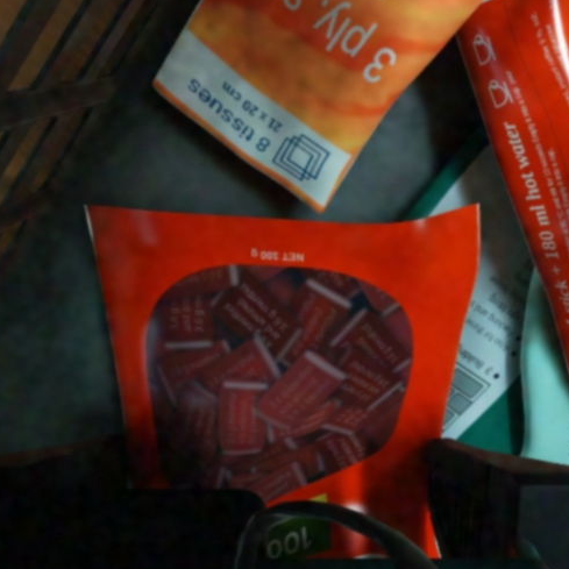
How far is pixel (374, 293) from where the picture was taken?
18.0 cm.
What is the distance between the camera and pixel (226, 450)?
19.6 cm.
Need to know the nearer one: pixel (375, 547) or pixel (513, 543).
Pixel (513, 543).
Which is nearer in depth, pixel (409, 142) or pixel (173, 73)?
Pixel (173, 73).
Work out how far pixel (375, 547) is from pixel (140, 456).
8.0 cm.
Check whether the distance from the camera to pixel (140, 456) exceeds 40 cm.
Nope.
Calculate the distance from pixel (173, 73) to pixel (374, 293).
7.5 cm.
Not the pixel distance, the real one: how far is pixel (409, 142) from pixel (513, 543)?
11.6 cm.
